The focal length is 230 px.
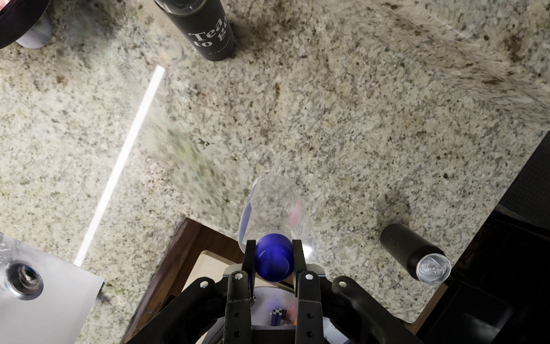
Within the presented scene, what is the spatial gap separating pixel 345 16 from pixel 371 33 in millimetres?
57

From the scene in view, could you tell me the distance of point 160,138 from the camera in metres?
0.443

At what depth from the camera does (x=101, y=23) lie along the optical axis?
1.343ft

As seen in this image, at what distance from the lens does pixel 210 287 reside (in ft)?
0.413

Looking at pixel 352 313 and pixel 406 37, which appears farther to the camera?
pixel 406 37

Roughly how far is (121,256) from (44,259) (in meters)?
0.406

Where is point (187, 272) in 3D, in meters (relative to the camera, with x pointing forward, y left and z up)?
(1.418, 0.552, -0.633)

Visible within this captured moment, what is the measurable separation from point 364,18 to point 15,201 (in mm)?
757

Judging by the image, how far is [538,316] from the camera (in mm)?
1177

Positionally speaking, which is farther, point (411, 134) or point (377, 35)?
point (411, 134)

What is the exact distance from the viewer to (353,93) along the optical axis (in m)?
0.432

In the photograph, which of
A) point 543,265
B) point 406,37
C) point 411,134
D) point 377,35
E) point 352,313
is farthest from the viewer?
point 543,265

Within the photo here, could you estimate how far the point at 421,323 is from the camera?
1.491 meters

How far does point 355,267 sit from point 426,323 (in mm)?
871

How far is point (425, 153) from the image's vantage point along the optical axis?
1.483ft

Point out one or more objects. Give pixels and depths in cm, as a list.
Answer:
- black soda can (409, 245): 38.5 cm

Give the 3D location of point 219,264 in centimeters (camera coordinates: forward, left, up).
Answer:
(53.9, 13.3, -22.0)

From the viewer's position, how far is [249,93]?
43.1 centimetres
